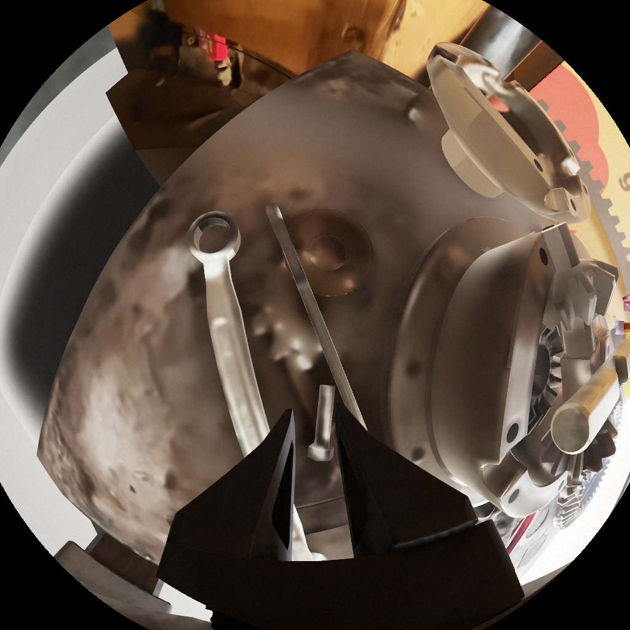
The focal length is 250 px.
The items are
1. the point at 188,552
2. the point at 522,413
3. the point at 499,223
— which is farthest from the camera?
the point at 499,223

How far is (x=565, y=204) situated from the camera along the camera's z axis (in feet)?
0.25

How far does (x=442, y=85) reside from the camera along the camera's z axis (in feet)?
0.27

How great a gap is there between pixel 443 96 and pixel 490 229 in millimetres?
90

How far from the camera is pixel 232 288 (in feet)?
0.36

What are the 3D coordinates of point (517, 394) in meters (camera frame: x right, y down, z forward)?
(0.072, 0.028, 0.064)

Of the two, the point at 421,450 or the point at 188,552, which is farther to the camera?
the point at 421,450

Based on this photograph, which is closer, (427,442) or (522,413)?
(522,413)

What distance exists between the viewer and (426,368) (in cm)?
11.1

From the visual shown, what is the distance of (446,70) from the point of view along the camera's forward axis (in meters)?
0.07

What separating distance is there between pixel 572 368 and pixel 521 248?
2.75 inches

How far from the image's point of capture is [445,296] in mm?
116

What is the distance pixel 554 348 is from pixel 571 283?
79mm

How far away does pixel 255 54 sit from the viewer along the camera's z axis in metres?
0.25

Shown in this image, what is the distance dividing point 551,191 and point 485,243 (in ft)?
0.20

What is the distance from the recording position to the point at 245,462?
0.06 metres

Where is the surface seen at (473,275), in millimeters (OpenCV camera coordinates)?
(80, -20, 105)
